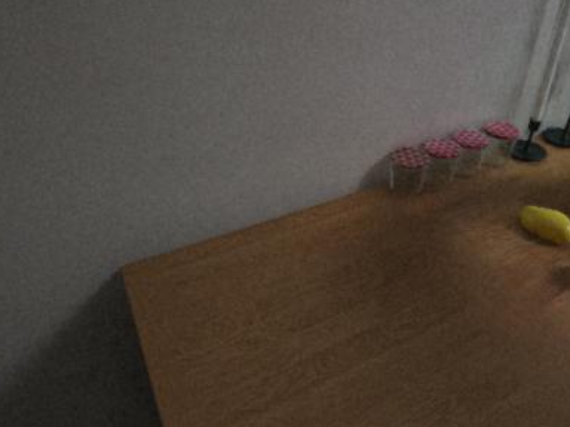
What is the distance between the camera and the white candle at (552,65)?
~1013 millimeters
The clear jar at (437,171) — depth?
~1029 millimeters
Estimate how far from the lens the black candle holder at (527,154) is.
~1142 millimeters
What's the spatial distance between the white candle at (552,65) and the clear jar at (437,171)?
~392 millimeters
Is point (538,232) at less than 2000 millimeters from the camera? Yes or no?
Yes
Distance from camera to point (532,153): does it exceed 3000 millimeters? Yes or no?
No
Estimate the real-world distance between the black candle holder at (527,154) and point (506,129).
~126 millimeters
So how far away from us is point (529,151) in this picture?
~1152 millimeters
